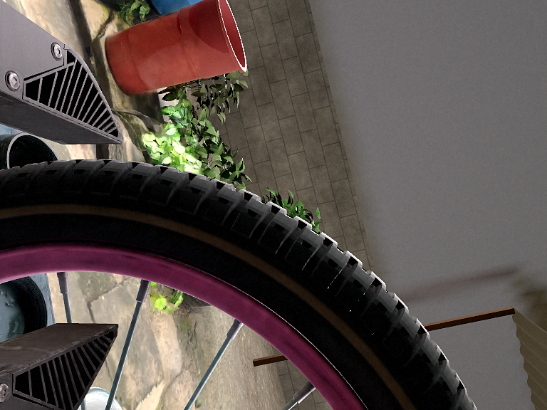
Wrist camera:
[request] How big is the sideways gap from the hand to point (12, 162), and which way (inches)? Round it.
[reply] 9in to the left
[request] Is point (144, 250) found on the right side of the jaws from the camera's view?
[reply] yes
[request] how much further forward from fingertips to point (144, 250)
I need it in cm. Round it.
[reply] 1cm
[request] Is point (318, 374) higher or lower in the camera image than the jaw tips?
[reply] lower
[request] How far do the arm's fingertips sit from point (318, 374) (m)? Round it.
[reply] 0.11m
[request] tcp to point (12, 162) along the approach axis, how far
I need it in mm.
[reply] 243mm
